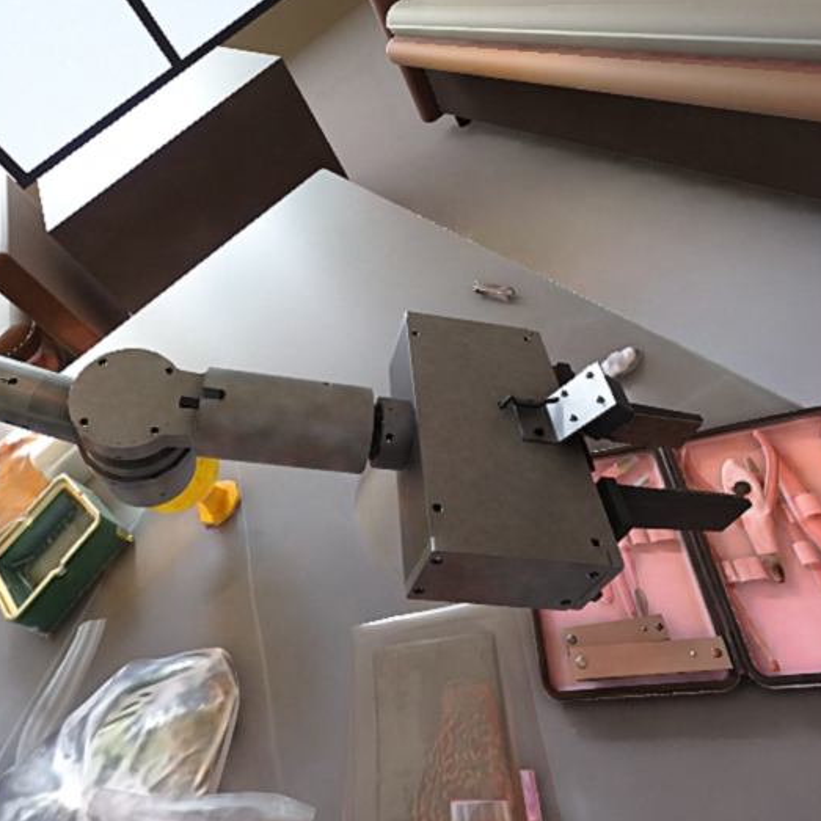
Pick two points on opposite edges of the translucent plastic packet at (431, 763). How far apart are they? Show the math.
Actual span ≈ 12.3 cm
Endpoints: (345, 781), (543, 741)
Span in the image = √((543 − 345)² + (781 − 741)²) = 202 px
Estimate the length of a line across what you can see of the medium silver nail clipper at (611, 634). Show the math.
Actual span ≈ 5.5 cm
Endpoints: (565, 641), (665, 626)
Span in the image = √((665 − 565)² + (641 − 626)²) = 101 px
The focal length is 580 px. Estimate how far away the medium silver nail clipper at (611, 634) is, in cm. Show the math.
Depth = focal length × actual span ÷ span in the image = 580 × 5.5 ÷ 101 = 31.6 cm
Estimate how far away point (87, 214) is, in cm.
124.7
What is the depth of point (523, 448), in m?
0.277
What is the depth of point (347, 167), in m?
1.966
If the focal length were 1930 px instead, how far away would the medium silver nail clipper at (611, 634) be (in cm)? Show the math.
Depth = focal length × actual span ÷ span in the image = 1930 × 5.5 ÷ 101 = 105.1 cm
